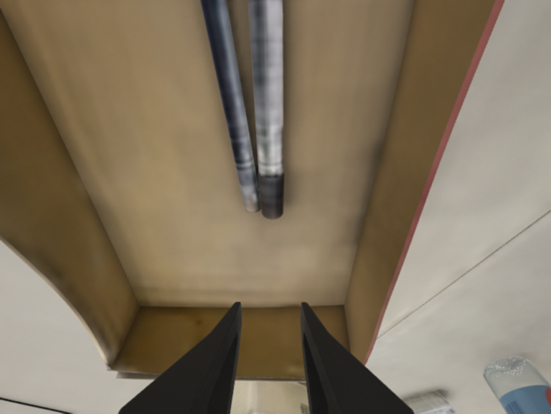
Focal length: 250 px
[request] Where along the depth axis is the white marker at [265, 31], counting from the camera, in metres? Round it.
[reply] 0.13 m.
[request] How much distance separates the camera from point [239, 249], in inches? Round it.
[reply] 9 in.
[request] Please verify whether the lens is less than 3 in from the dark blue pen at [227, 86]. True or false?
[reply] False.
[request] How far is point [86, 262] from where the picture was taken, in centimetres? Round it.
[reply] 19 cm.
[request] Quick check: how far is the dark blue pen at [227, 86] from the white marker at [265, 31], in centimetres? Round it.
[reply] 3 cm.
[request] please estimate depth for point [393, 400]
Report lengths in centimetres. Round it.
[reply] 7 cm.
